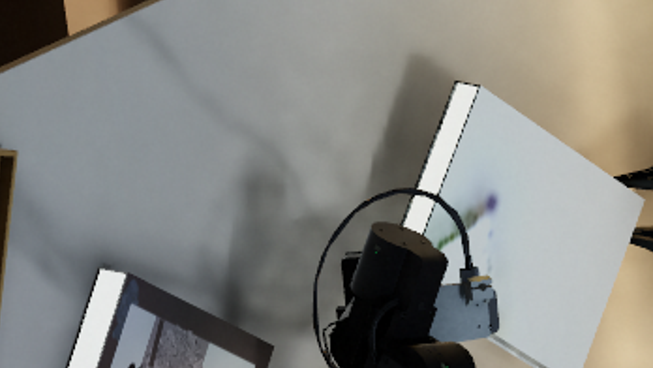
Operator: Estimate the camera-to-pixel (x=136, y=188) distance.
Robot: Roughly 13.9 feet.
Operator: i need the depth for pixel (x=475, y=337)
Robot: Roughly 14.1 feet.
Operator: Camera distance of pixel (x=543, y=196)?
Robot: Roughly 14.8 feet.
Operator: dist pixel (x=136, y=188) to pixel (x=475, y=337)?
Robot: Roughly 1.1 feet.
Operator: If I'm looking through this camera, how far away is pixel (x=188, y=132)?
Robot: Roughly 14.0 feet.
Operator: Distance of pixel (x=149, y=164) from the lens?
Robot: Roughly 13.9 feet.
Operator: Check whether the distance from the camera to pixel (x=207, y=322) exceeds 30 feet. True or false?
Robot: False.
